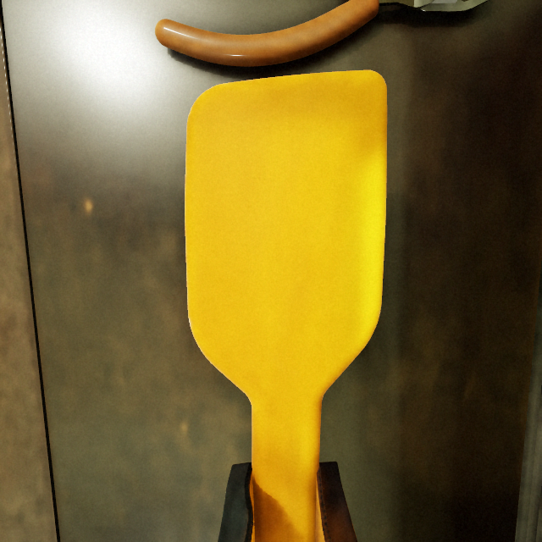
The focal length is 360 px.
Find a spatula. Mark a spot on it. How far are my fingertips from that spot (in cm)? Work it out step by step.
Where the fingertips would meet: at (284, 491), depth ≈ 11.0 cm
Spatula: at (266, 181), depth ≈ 9.1 cm
Forward = object depth − fingertip depth = 9.1 − 11.0 = -1.9 cm
Right of the fingertips ≈ -0.5 cm
Down from the fingertips ≈ -9.1 cm
Straight-line distance = √(forward² + right² + down²) = √((-1.9)² + (-0.5)² + (-9.1)²) = 9.3 cm
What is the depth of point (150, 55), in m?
0.142
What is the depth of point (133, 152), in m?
0.148
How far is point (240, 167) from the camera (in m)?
0.091
